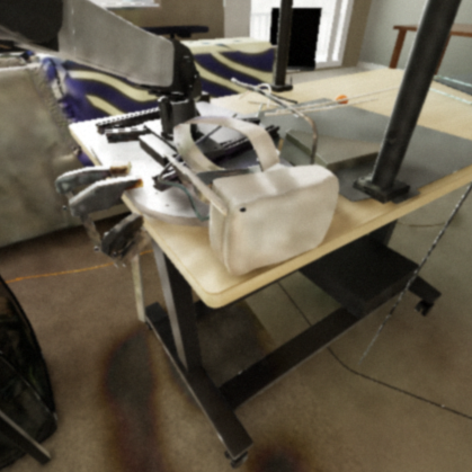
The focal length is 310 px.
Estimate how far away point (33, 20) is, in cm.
24.0
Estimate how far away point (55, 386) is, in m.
1.02
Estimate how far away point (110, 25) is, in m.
0.33
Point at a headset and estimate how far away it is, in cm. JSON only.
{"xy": [282, 207], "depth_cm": 30.6}
